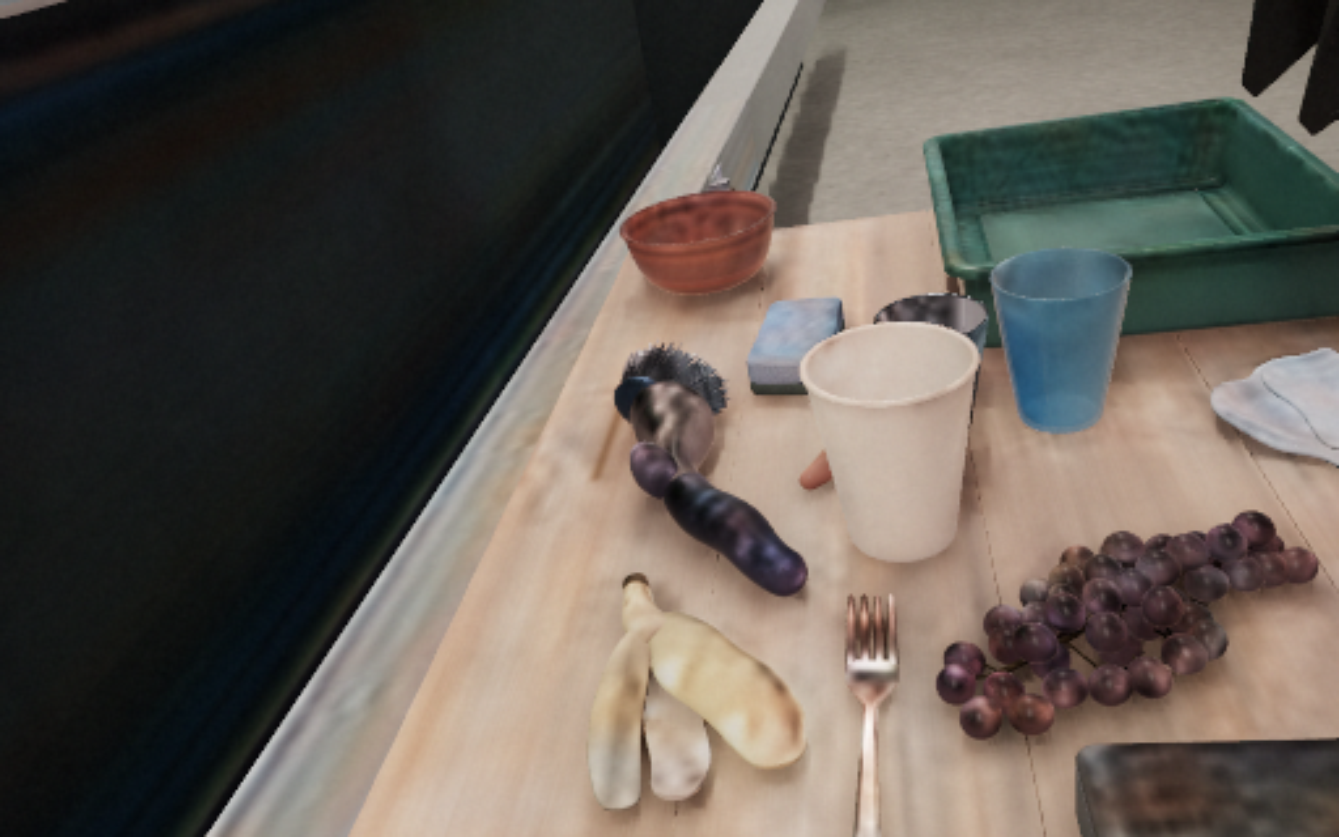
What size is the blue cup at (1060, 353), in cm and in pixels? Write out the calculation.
Real size ≈ 11.5 cm
Opposite edges: (1060, 249), (1060, 433)
Apparent size = 433 - 249 = 184 px
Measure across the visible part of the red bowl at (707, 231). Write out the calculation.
Real size ≈ 12.7 cm
Opposite edges: (625, 243), (771, 243)
Apparent size = 771 - 625 = 146 px
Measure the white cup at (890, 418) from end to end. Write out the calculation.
Real size ≈ 13.1 cm
Opposite edges: (890, 322), (890, 562)
Apparent size = 562 - 322 = 240 px
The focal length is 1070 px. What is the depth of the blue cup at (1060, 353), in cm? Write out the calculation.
Depth = focal length * real size / apparent size = 1070 * 11.5 / 184 = 66.9 cm
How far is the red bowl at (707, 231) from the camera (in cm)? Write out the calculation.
Depth = focal length * real size / apparent size = 1070 * 12.7 / 146 = 93.1 cm
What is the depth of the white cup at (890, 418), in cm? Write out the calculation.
Depth = focal length * real size / apparent size = 1070 * 13.1 / 240 = 58.4 cm
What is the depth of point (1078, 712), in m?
0.47
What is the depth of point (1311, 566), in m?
0.51
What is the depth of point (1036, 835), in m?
0.42
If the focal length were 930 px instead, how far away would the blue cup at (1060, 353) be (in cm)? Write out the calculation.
Depth = focal length * real size / apparent size = 930 * 11.5 / 184 = 58.1 cm
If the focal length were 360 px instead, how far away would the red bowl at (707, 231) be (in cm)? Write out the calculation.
Depth = focal length * real size / apparent size = 360 * 12.7 / 146 = 31.3 cm
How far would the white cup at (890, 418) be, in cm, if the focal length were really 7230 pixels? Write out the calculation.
Depth = focal length * real size / apparent size = 7230 * 13.1 / 240 = 394.6 cm
